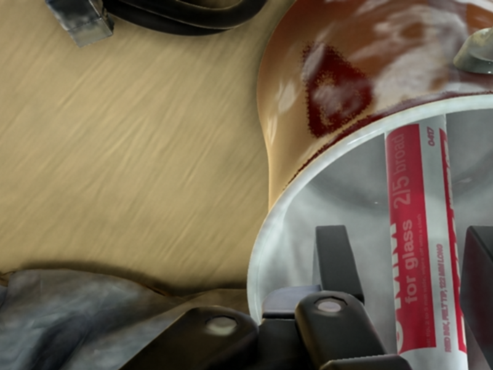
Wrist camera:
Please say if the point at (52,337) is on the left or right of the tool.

left

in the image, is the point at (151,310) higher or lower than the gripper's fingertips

Lower

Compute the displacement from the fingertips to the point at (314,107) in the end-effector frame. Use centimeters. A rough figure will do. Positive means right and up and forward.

[-2, 4, 1]

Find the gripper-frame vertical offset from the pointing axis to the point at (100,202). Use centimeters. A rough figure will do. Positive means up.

-2

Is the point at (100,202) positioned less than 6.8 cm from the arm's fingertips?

No

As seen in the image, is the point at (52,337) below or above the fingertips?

Below

